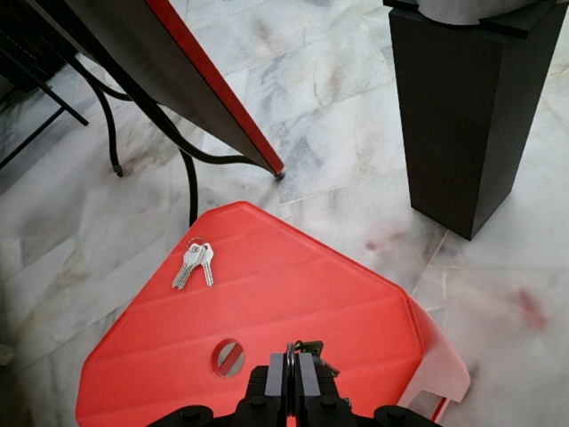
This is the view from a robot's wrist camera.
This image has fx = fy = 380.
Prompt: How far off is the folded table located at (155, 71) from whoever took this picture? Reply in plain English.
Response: Maybe 648 millimeters.

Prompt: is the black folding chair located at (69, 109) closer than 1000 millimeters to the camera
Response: no

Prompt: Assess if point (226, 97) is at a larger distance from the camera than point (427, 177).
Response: no

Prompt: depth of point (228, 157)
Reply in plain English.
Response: That's 860 millimeters.

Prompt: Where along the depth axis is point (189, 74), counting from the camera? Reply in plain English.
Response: 510 millimeters from the camera.

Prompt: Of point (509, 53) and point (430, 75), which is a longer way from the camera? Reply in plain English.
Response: Point (430, 75) is more distant.

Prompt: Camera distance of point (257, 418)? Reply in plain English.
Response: Roughly 103 millimeters.

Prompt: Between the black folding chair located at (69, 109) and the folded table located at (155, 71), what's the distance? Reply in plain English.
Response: Best guess: 957 millimeters.

